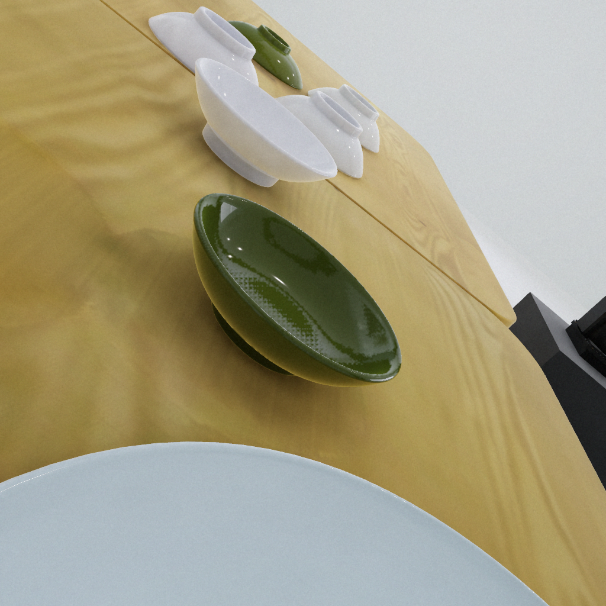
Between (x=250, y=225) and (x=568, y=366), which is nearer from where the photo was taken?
(x=250, y=225)

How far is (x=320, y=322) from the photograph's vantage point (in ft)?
0.870

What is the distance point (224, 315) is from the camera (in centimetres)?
21.4

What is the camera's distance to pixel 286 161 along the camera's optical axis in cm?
34.4

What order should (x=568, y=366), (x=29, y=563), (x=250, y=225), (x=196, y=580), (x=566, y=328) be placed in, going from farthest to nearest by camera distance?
(x=566, y=328), (x=568, y=366), (x=250, y=225), (x=196, y=580), (x=29, y=563)

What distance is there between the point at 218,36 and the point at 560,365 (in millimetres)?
393

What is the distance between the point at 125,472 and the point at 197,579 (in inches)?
0.91

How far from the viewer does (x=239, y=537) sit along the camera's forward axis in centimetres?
13.4

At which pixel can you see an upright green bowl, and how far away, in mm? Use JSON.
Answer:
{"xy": [261, 252], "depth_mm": 269}

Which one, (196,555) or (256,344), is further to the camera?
(256,344)

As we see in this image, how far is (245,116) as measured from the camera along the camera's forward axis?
40.5 centimetres

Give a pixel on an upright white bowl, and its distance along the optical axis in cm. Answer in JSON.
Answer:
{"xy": [267, 126], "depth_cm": 41.2}

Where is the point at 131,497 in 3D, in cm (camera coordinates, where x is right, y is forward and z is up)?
(-2.9, 11.8, -3.3)

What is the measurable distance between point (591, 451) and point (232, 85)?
0.467 m

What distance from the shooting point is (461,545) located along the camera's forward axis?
0.176 meters

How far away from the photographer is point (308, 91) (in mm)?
710

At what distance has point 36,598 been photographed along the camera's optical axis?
97 millimetres

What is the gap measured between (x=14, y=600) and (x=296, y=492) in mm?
68

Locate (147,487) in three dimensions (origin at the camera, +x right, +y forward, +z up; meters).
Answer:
(-0.027, 0.122, -0.032)
